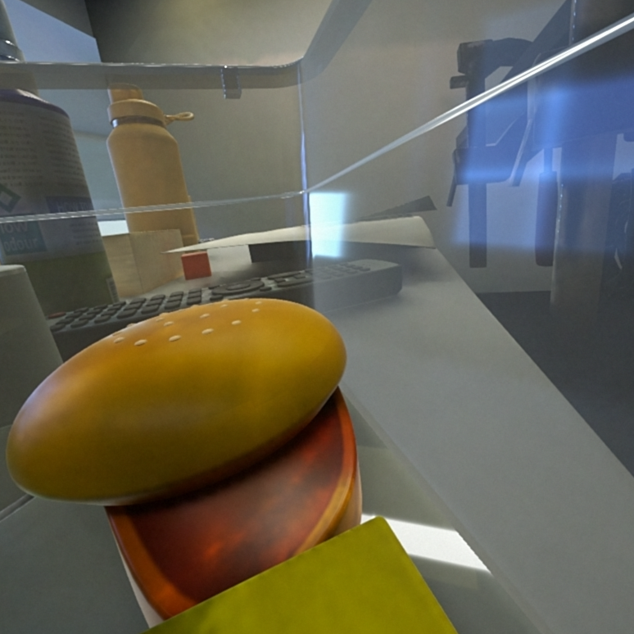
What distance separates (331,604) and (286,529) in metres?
0.01

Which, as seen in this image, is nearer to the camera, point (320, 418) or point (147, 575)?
point (147, 575)

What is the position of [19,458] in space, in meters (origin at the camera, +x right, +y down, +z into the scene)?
(-0.047, 0.021, 0.054)

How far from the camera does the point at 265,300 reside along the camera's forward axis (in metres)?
0.09

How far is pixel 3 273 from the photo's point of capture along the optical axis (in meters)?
0.07

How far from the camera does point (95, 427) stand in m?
0.05

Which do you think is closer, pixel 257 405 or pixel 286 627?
pixel 286 627

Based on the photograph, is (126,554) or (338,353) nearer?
(126,554)

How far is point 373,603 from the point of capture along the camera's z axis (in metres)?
0.03

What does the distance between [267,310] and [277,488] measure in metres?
0.04

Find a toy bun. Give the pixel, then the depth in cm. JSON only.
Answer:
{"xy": [178, 382], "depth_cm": 5.4}

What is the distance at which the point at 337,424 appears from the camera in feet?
0.21

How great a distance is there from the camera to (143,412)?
51 millimetres

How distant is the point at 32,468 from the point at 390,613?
0.178 feet

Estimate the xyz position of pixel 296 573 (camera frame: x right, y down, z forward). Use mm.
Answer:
(-2, 26, 35)

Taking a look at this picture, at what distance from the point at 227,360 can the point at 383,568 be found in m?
0.04

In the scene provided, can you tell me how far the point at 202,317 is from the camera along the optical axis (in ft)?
0.25

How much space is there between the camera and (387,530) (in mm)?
38
